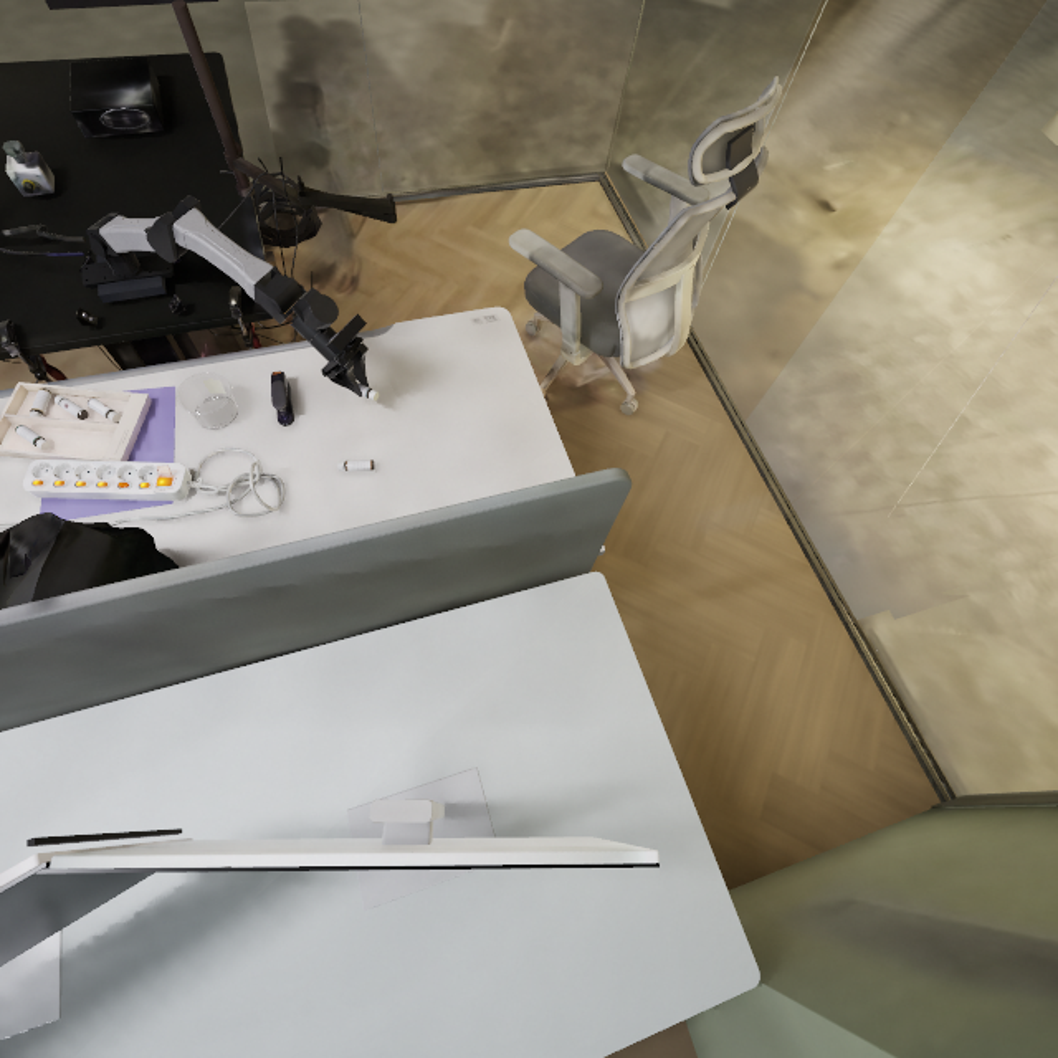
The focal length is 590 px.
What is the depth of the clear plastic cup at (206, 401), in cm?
137.7
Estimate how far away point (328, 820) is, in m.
1.033
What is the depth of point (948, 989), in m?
0.814
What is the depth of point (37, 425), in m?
1.318
